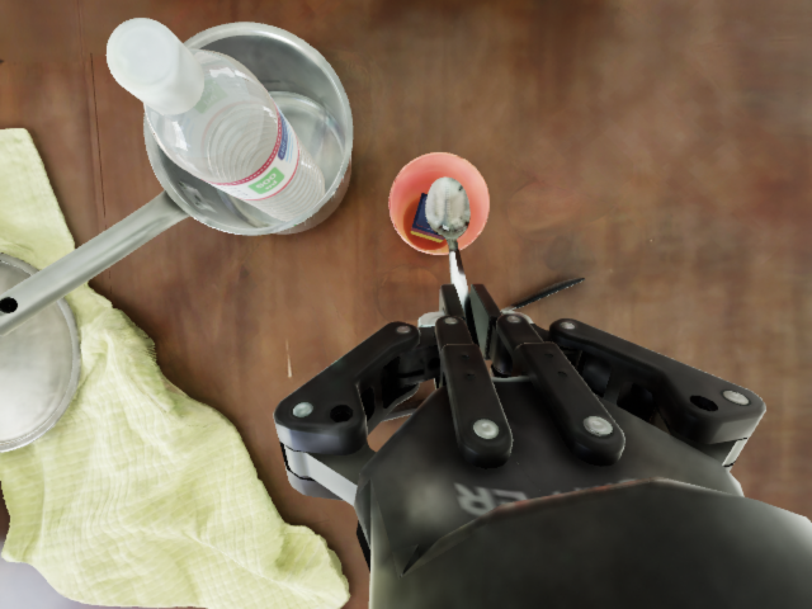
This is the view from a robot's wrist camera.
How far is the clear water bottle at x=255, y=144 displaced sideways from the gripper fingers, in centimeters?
Best guess: 10.5 centimeters to the left.
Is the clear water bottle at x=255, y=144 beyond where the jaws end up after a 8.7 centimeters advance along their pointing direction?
No
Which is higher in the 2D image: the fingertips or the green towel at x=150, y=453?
In the 2D image, the fingertips appear higher than the green towel at x=150, y=453.
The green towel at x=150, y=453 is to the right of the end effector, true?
No
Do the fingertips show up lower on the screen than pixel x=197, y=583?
No.
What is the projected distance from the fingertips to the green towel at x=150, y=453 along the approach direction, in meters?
Around 0.075 meters forward.
